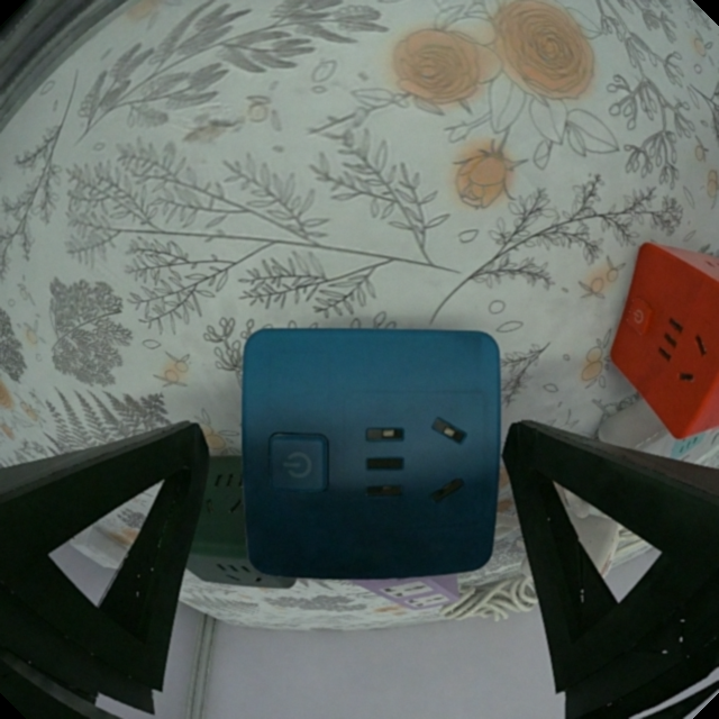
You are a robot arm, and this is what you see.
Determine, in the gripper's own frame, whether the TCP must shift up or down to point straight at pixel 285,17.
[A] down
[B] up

B

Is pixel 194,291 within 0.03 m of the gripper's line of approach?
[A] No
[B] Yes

A

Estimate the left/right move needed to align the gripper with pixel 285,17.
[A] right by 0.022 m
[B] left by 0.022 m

B

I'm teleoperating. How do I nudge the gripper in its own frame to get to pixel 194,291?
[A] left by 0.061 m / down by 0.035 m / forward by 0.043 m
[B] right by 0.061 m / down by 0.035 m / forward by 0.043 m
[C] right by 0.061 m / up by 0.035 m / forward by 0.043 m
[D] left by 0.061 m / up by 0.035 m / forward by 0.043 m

D

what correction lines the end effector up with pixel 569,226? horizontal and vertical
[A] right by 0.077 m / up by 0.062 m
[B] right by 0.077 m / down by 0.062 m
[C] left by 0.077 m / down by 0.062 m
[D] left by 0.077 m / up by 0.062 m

A

